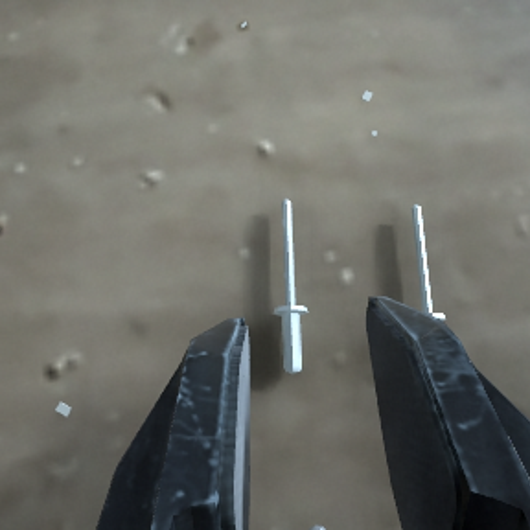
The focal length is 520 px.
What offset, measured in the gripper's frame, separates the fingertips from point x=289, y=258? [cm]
Left: 0.2 centimetres, then up: 0.5 centimetres, then forward: 1.8 centimetres.
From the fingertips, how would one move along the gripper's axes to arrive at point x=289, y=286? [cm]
Left: 0.2 centimetres, then up: 0.0 centimetres, then forward: 1.3 centimetres.
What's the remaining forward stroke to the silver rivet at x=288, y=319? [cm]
0.7 centimetres.
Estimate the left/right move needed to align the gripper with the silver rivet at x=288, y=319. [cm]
Left: 0.3 centimetres.
